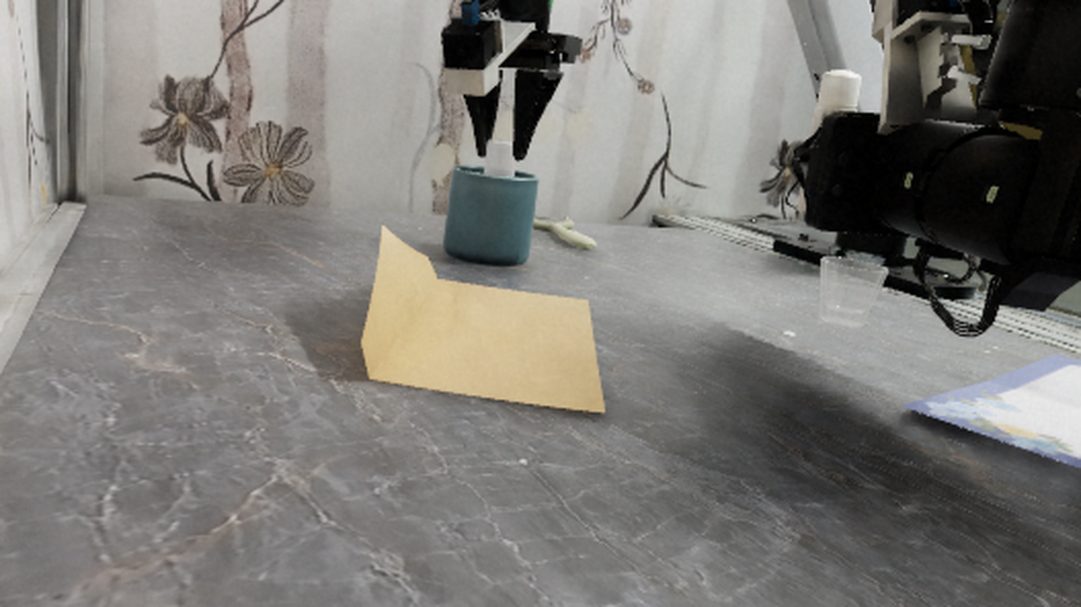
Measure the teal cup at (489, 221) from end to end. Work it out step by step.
Physical size ≈ 7.4 cm
Opposite edges: (484, 266), (495, 176)
Size in pixels = √((495 − 484)² + (266 − 176)²) = 91 px
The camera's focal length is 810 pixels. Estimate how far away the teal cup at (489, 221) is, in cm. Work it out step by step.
Depth = focal length × physical size / size in pixels = 810 × 7.4 / 91 = 65.9 cm
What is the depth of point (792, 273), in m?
0.793
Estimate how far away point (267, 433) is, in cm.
31.6
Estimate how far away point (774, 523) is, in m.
0.289
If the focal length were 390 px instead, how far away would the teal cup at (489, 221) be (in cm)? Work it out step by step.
Depth = focal length × physical size / size in pixels = 390 × 7.4 / 91 = 31.7 cm
